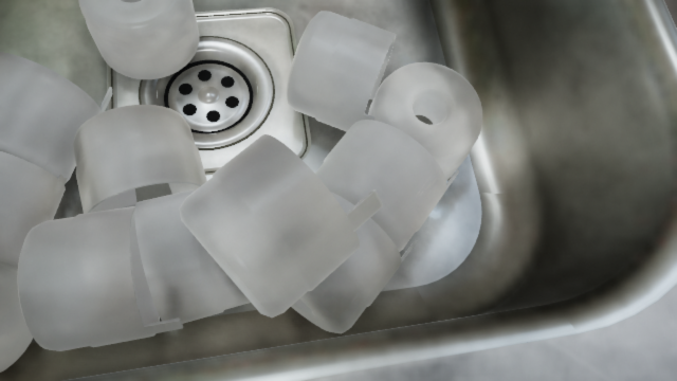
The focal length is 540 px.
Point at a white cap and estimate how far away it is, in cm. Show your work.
Position in the image: (324, 55)
Opposite edges: (324, 122), (353, 18)
Apparent size = sqrt((353 - 324)^2 + (122 - 18)^2) = 108 px
True size: about 5.1 cm
Distance from the camera = focal length * true size / apparent size = 540 * 5.1 / 108 = 25.5 cm
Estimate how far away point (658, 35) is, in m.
0.192
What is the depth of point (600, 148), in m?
0.221
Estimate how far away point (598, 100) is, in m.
0.220
